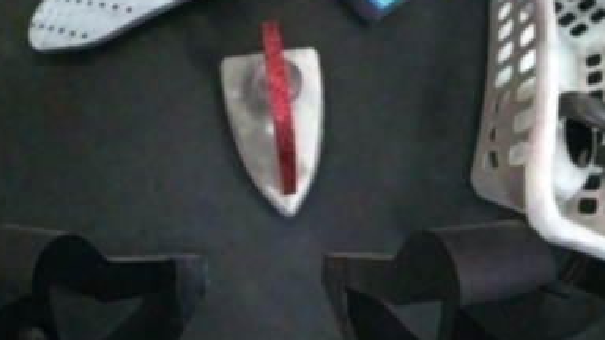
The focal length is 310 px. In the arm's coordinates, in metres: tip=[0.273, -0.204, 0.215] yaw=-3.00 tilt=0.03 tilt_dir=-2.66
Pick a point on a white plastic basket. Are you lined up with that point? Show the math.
White plastic basket: at (519, 49)
Where the gripper would land: (270, 225)
Gap right in the image ≈ 0.199 m
Gap up in the image ≈ 0.134 m
Image right, in the arm's axes = (cos(yaw), sin(yaw)) = (cos(-3.00), sin(-3.00)) = (-0.990, -0.141)
Image up, in the arm's axes = (-sin(yaw), cos(yaw)) = (0.141, -0.990)
Move = gap right · image right + gap up · image up = 0.199 · (-0.990, -0.141) + 0.134 · (0.141, -0.990) = (-0.178, -0.161) m
New position = tip + move = (0.273, -0.204) + (-0.178, -0.161) = (0.095, -0.365) m
Length of the move = √((-0.178)² + (-0.161)²) = 0.240 m
Lined up (within 0.02 m)? 0.240 ≥ 0.02, so no
